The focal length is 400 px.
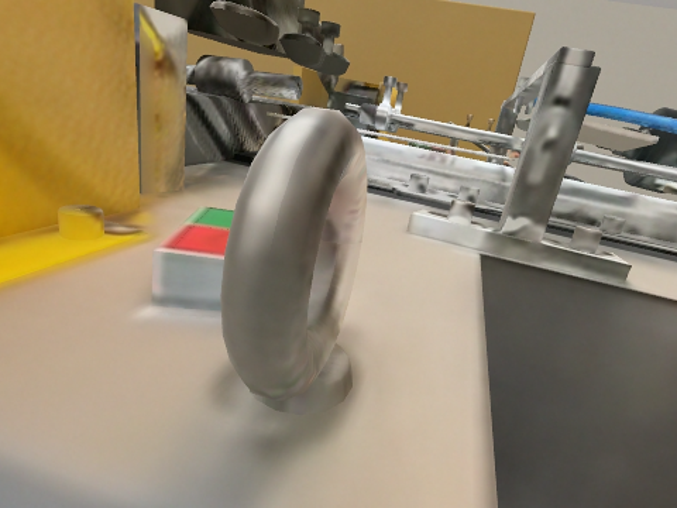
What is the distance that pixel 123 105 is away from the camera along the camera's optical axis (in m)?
0.13

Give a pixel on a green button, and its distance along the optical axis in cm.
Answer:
(213, 218), 11.1 cm

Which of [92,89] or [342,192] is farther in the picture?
[92,89]

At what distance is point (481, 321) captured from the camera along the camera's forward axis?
0.10m

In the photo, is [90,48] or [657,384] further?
[657,384]

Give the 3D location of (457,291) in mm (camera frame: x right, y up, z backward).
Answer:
(36, -11, -118)

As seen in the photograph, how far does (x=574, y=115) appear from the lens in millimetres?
143

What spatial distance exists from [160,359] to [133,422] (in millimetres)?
15

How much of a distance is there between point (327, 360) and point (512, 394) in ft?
0.44

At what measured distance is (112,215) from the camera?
0.14m

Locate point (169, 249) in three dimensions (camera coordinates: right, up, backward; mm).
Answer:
(-34, 1, -86)

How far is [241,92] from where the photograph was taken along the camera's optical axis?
0.841 ft

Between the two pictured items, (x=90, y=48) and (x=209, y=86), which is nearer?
(x=90, y=48)

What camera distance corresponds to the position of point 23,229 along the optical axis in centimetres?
11.1

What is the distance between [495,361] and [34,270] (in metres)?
0.16

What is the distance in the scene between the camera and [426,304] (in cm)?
10.7

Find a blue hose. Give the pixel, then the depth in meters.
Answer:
(626,116), 0.308 meters

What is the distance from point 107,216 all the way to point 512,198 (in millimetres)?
146

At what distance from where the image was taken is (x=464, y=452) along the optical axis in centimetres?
6.0
